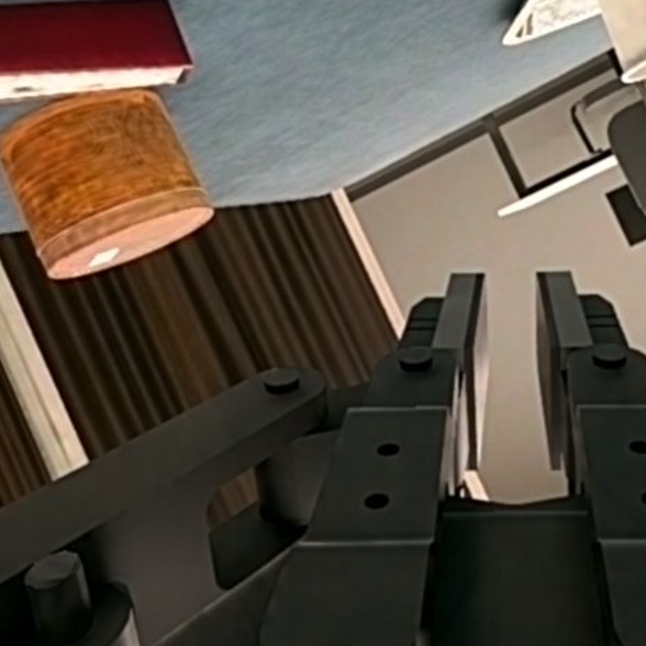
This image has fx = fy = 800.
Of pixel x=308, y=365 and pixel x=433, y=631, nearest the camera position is pixel x=433, y=631.
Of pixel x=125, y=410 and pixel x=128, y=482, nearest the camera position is pixel x=128, y=482.
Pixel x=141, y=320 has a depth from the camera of 112.8 centimetres.
